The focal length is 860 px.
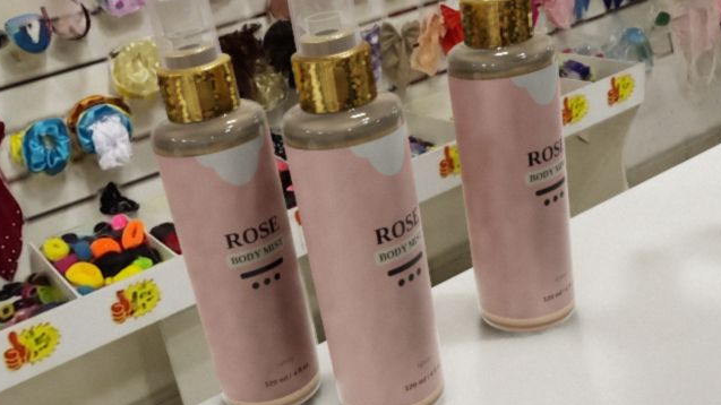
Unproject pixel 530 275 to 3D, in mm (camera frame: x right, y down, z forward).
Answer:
(68, 29, 346)

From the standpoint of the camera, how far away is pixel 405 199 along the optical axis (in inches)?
11.39

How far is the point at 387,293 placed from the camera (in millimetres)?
294

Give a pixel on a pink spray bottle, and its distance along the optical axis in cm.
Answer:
(382,335), 30.0 cm

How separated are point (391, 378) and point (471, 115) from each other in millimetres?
102

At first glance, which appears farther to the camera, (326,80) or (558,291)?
(558,291)

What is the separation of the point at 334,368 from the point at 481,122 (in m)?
0.107

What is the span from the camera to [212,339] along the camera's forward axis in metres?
0.327

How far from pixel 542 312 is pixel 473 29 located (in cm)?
11.8

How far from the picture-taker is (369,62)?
10.99 inches

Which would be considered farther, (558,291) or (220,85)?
(558,291)

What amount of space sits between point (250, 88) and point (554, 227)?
5.923 feet

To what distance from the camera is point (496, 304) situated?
35.7 centimetres

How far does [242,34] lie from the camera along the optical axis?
208.1cm

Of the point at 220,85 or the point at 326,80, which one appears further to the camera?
the point at 220,85

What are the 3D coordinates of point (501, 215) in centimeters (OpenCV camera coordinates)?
(5.5, 0.5, 33.7)

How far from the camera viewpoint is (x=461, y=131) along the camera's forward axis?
335 millimetres

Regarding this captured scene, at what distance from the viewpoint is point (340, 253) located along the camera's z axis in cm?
28.9
